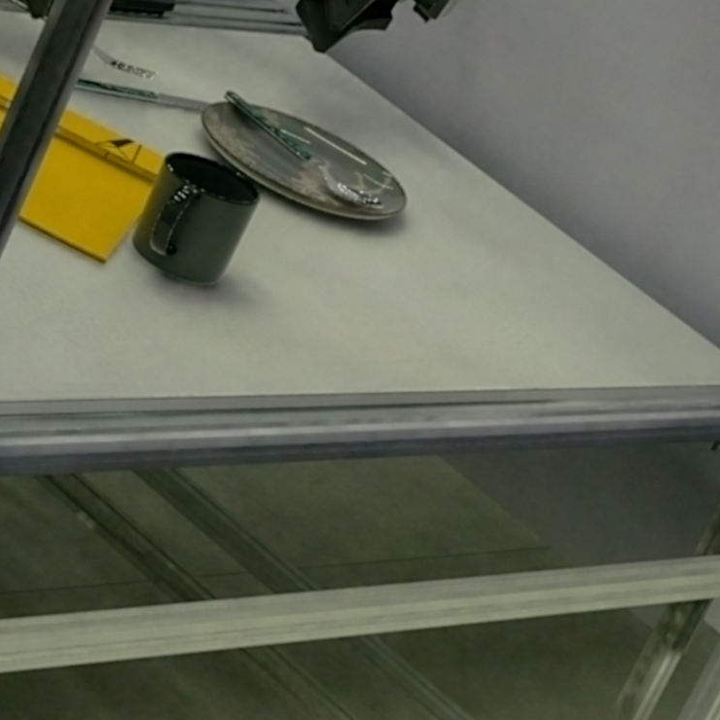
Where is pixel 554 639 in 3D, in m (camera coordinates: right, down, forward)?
(0.249, 0.359, 5.093)

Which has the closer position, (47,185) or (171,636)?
(171,636)

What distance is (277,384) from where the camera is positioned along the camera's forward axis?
333.4 cm

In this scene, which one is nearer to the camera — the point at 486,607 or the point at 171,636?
the point at 171,636

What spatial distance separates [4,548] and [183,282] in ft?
4.132

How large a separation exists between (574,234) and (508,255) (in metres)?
0.195

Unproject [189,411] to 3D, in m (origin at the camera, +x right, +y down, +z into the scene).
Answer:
(-0.139, 0.042, 3.233)

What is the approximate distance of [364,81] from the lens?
4246mm

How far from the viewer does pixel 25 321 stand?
3.224m

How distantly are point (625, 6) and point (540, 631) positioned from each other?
4.209 feet

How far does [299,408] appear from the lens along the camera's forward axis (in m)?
3.339

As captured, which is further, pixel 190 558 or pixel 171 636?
pixel 190 558

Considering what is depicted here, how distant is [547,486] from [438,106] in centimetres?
42.3

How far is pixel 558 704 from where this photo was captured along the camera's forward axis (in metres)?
4.920

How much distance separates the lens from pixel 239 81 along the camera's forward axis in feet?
13.209

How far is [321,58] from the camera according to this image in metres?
4.214

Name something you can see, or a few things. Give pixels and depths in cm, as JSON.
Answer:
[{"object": "spoon", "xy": [245, 107], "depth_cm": 387.2}, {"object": "dark green mug", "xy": [208, 218], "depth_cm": 342.9}]

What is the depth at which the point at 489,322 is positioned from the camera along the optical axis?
3697 millimetres
